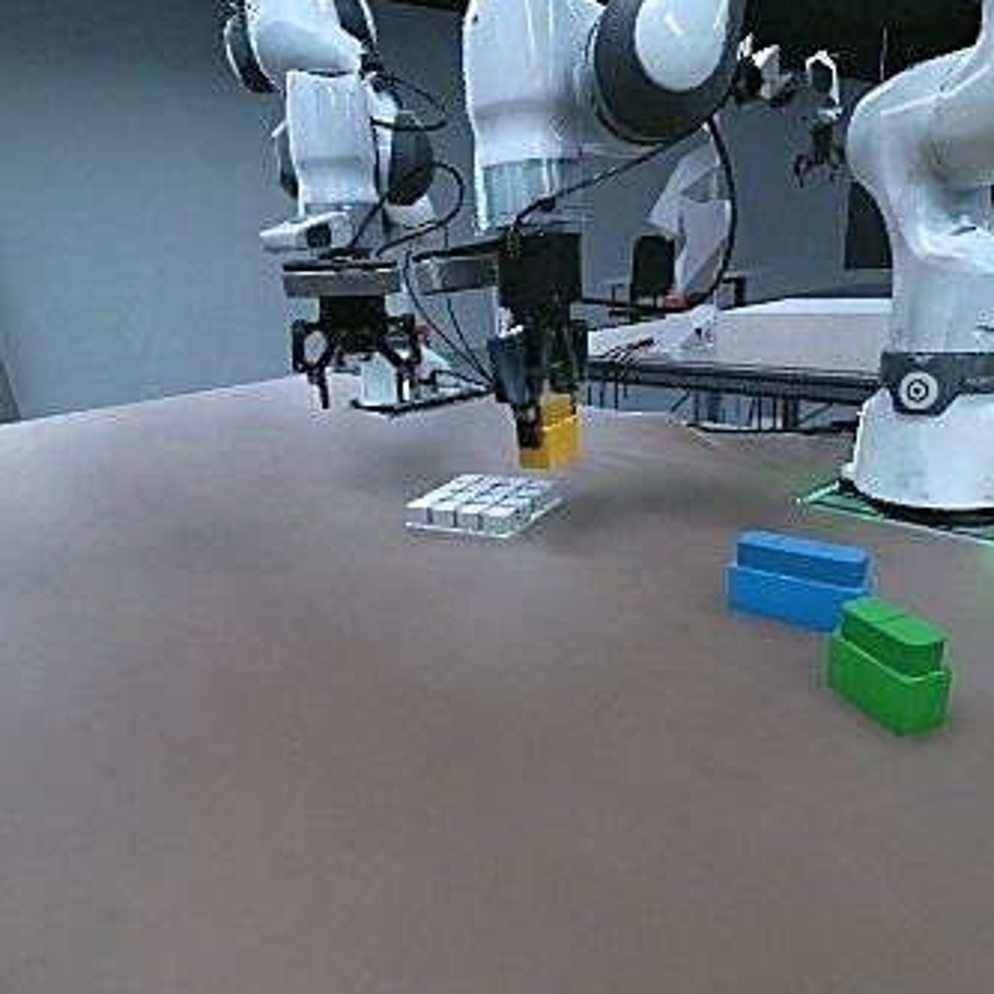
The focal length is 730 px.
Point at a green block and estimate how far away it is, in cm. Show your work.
Position in the image: (905, 661)
Opposite edges: (868, 713), (915, 618)
Apparent size = √((915 - 868)² + (713 - 618)²) = 106 px
True size ≈ 6.2 cm
Depth = focal length × true size / apparent size = 730 × 6.2 / 106 = 42.7 cm
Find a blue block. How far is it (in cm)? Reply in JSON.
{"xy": [819, 577], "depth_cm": 51.5}
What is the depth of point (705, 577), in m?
0.627
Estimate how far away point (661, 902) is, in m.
0.320
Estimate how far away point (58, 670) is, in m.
0.558
